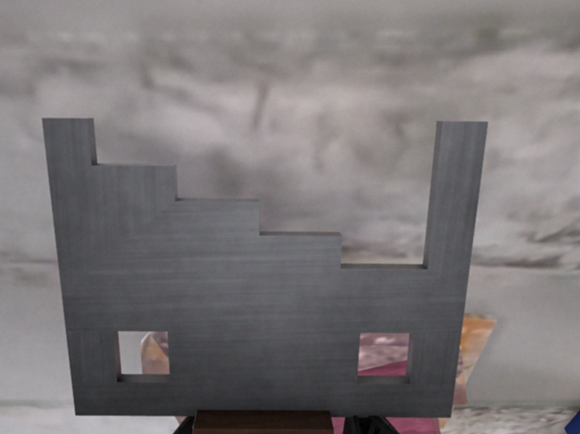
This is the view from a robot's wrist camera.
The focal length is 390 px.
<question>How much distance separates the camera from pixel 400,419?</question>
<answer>The camera is 19.2 centimeters from pixel 400,419.</answer>
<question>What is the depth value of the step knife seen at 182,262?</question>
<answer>9.0 centimeters from the camera.</answer>
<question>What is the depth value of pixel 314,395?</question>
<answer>Maybe 10.2 centimeters.</answer>
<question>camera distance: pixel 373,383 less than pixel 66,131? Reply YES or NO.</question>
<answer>NO.</answer>
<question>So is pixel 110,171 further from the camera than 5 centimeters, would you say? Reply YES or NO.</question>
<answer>YES.</answer>
